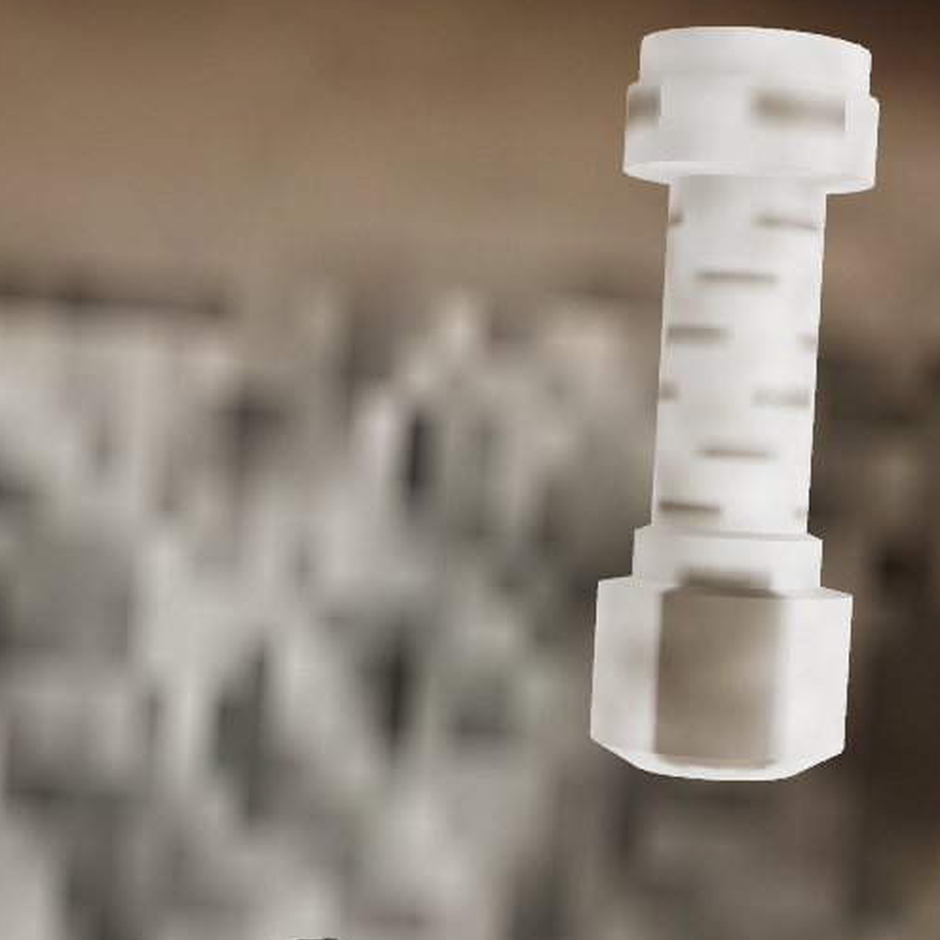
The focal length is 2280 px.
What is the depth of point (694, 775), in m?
0.164
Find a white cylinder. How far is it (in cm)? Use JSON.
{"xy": [728, 587], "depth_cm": 16.3}
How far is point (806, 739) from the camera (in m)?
0.164
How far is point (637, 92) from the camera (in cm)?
16.4
